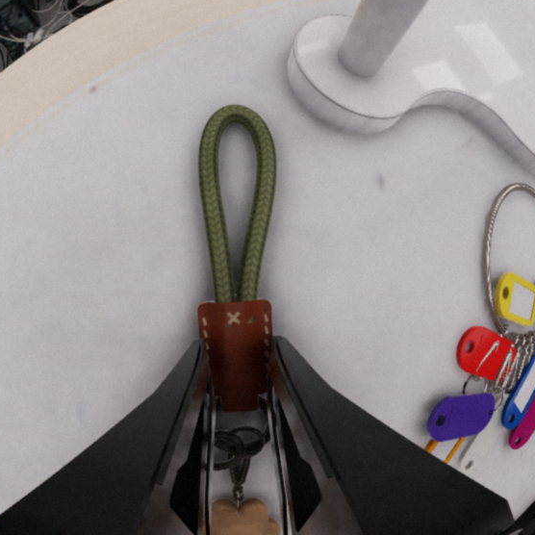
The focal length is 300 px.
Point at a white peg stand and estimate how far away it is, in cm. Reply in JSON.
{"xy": [464, 58], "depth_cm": 9.5}
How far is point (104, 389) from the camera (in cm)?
10.0
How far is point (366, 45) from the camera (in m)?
0.075
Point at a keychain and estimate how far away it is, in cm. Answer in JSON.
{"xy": [240, 338], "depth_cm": 9.2}
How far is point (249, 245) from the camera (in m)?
0.094
